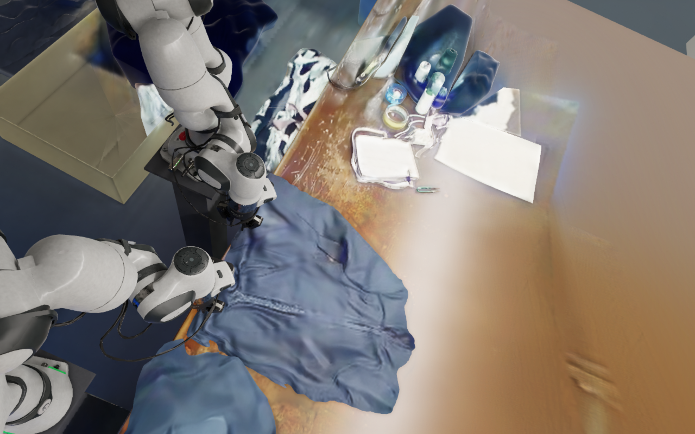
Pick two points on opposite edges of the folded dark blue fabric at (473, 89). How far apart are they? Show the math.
Real size ≈ 13.7 cm
Edges: (457, 79), (484, 96)
Size in pixels = √((484 − 457)² + (96 − 79)²) = 32 px
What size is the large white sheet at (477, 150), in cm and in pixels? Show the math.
Real size ≈ 41.6 cm
Edges: (442, 136), (537, 174)
Size in pixels = √((537 − 442)² + (174 − 136)²) = 102 px
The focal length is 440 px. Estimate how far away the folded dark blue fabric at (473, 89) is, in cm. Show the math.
Depth = focal length × real size / size in pixels = 440 × 13.7 / 32 = 188.4 cm
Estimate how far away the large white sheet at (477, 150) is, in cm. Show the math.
Depth = focal length × real size / size in pixels = 440 × 41.6 / 102 = 179.5 cm
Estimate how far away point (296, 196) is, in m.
1.463
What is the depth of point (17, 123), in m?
2.227
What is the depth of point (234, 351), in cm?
119.3
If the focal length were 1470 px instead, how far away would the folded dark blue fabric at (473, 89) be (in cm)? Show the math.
Depth = focal length × real size / size in pixels = 1470 × 13.7 / 32 = 629.3 cm
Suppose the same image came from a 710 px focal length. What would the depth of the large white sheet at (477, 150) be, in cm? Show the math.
Depth = focal length × real size / size in pixels = 710 × 41.6 / 102 = 289.6 cm
